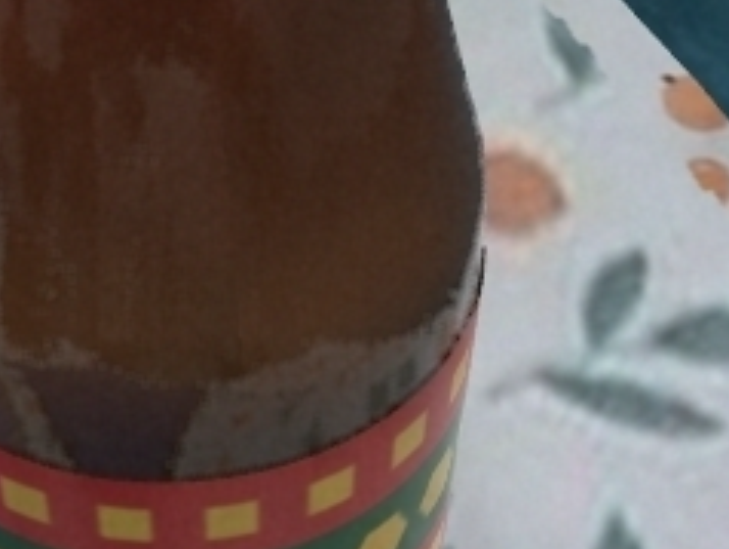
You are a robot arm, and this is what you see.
1. Can you tell how far the soda bottle located at (87, 142) is from the camera in cm?
12.9
2. So how far away from us is pixel (78, 369) in this picture in cm?
14.0
3. Could you tell me how far apart the soda bottle located at (87, 142) and pixel (448, 277) really are in cm?
3.9
